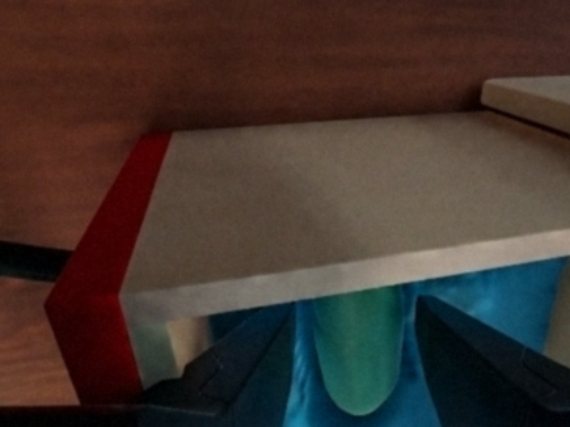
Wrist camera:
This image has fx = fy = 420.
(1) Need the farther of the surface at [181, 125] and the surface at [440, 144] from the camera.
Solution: The surface at [181, 125].
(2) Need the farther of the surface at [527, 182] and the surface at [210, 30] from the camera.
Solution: The surface at [210, 30].
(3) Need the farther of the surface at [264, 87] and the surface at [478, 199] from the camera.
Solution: The surface at [264, 87].
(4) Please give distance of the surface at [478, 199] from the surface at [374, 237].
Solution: 27 millimetres.
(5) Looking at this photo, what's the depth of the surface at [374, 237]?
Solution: 68 millimetres.
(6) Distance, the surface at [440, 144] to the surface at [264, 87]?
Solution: 58 millimetres.
